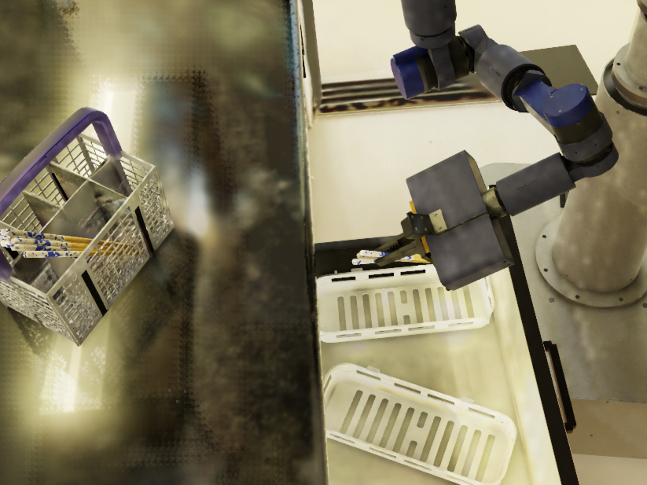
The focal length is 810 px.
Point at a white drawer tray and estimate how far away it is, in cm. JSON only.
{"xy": [336, 402], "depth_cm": 116.5}
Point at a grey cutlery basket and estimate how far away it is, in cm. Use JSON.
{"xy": [88, 211], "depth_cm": 101.7}
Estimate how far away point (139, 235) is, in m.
1.029
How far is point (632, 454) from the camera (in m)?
1.702
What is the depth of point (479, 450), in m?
1.115
